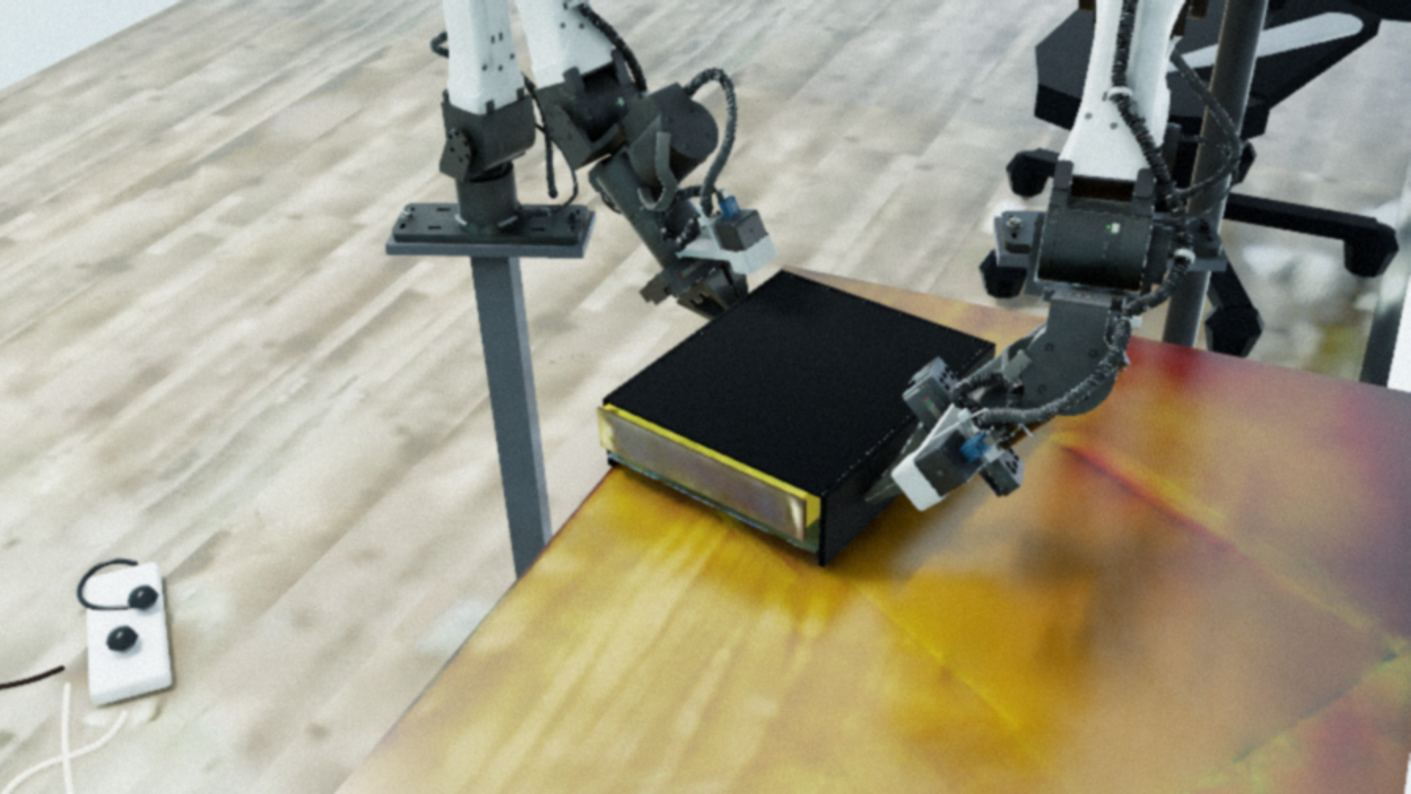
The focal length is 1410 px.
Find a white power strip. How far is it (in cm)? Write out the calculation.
Pixel: (139, 637)
Edge pixels: (88, 633), (165, 622)
Size in pixels = sqrt((165 - 88)^2 + (633 - 622)^2) = 78 px
Physical size: about 11.1 cm
Depth = focal length * physical size / size in pixels = 1410 * 11.1 / 78 = 200.7 cm
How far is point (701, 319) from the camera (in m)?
2.698
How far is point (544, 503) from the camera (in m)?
1.704
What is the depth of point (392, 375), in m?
2.614
